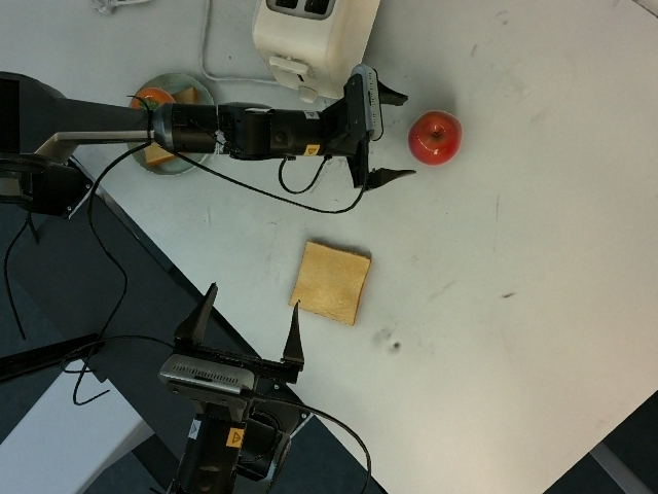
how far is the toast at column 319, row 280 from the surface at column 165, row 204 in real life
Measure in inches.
12.8 in
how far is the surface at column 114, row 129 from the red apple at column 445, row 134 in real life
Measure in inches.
16.6 in
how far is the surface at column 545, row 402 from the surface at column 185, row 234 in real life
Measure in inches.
25.8 in
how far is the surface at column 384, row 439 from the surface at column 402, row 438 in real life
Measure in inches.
1.2 in
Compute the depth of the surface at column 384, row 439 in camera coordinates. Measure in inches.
25.5 in
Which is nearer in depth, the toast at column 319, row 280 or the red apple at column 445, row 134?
the red apple
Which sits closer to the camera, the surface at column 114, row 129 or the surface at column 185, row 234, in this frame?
the surface at column 114, row 129
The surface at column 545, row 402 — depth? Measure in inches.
23.6 in
